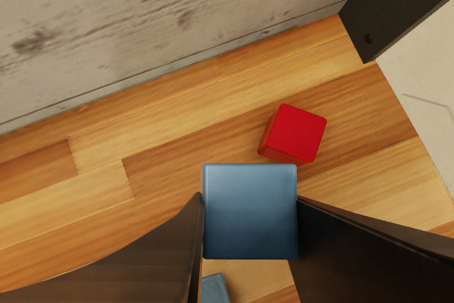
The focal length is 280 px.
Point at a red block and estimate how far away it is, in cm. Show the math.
Position in the image: (280, 133)
Edge pixels: (265, 126), (318, 146)
Size in pixels = sqrt((318 - 265)**2 + (146 - 126)**2) = 57 px
Actual size ~ 3.6 cm
Distance = focal length * actual size / size in pixels = 280 * 3.6 / 57 = 17.7 cm
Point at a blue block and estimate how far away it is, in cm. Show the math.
Position in the image: (236, 204)
Edge pixels: (249, 163), (249, 259)
Size in pixels = 259 - 163 = 96 px
Actual size ~ 2.9 cm
Distance = focal length * actual size / size in pixels = 280 * 2.9 / 96 = 8.5 cm
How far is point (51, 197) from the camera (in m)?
0.192
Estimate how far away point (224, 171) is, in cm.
8.5
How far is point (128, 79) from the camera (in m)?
0.189
